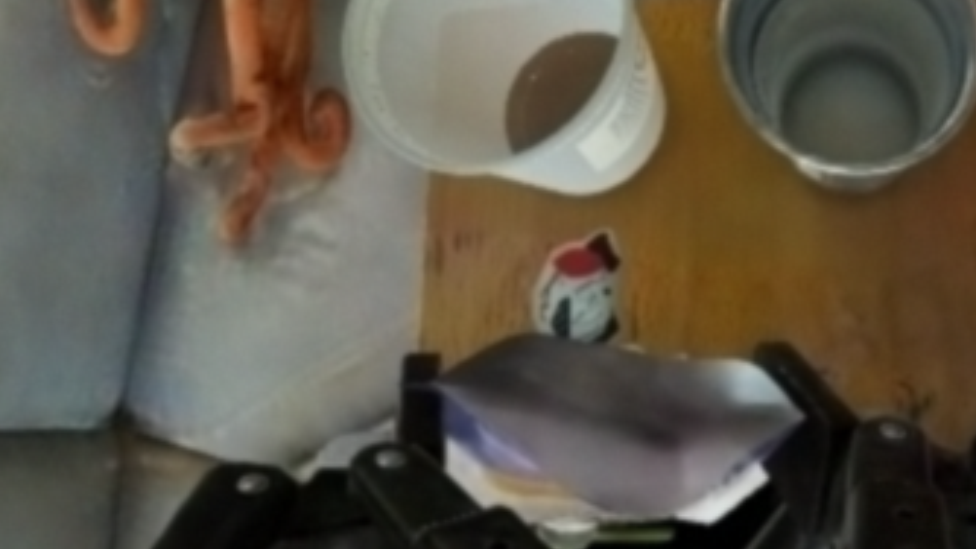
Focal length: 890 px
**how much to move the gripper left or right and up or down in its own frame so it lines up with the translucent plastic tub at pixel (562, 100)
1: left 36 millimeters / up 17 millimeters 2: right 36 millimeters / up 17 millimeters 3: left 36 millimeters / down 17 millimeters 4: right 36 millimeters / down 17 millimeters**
2

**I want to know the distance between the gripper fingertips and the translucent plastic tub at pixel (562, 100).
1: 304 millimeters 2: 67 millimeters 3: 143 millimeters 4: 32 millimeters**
1

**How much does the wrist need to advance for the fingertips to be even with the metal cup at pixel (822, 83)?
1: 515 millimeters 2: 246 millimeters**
2

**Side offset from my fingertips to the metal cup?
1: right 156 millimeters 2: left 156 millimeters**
1

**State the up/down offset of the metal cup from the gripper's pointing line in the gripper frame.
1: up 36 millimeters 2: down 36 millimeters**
1

